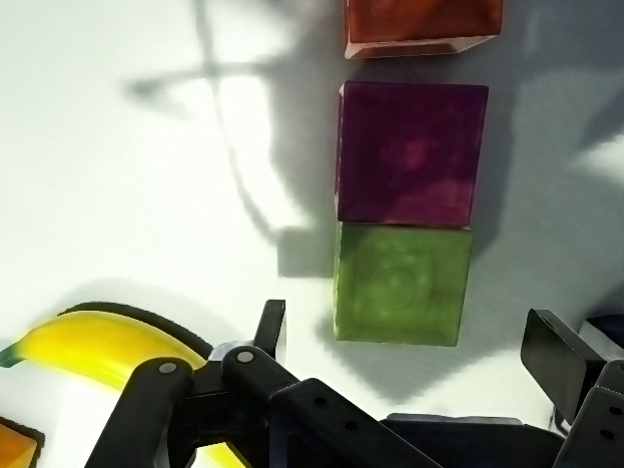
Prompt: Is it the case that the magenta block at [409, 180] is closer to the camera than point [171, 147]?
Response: yes

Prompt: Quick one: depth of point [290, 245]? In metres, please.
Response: about 0.240 m

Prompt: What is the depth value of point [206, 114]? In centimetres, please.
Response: about 22.4 cm

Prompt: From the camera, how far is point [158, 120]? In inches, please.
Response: about 8.9 in

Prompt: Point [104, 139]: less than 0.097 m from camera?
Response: no

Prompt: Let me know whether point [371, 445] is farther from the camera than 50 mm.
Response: yes

